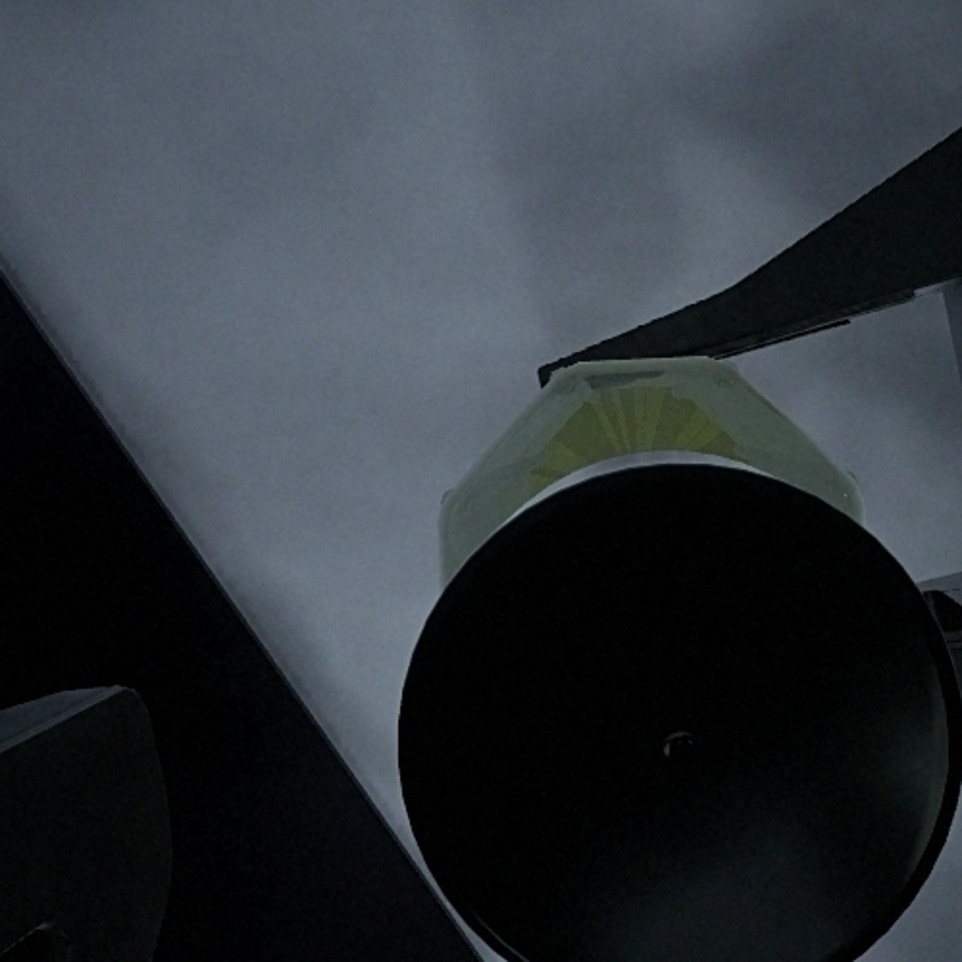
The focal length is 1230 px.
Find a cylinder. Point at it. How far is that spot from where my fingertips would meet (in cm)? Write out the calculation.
Where the fingertips would meet: at (629, 762), depth ≈ 7.5 cm
Cylinder: at (591, 772), depth ≈ 6.5 cm
Forward = object depth - fingertip depth = 6.5 - 7.5 = -1.0 cm
Right of the fingertips ≈ -0.2 cm
Down from the fingertips ≈ -0.1 cm
Total distance = √(forward² + right² + down²) = √((-1.0)² + (-0.2)² + (-0.1)²) = 1.0 cm
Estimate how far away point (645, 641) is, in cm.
6.4
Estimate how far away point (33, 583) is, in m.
0.293
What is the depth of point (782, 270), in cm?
17.7
